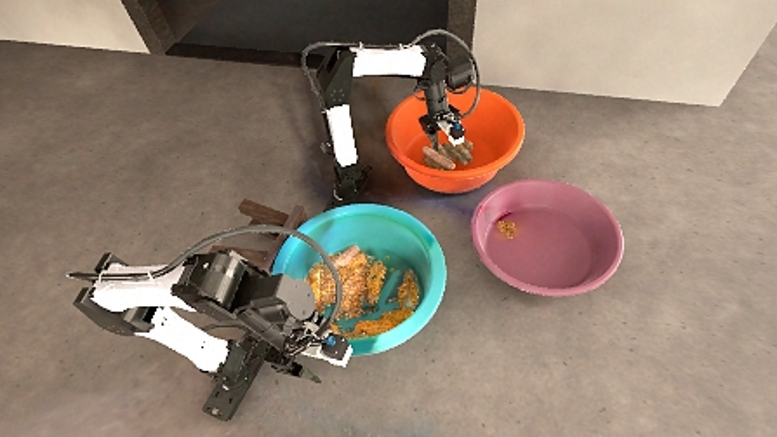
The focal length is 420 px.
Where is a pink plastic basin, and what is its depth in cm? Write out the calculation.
Location: (543, 253)
Edges: (471, 237), (621, 237)
Span in pixels = 621 - 471 = 150 px
Real span ≈ 36.7 cm
Depth = focal length × real span / span in pixels = 420 × 36.7 / 150 = 102.8 cm
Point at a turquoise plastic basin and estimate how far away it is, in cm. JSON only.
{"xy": [343, 225], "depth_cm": 113.5}
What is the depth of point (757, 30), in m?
1.187
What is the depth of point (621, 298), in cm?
104.5
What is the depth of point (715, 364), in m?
0.935
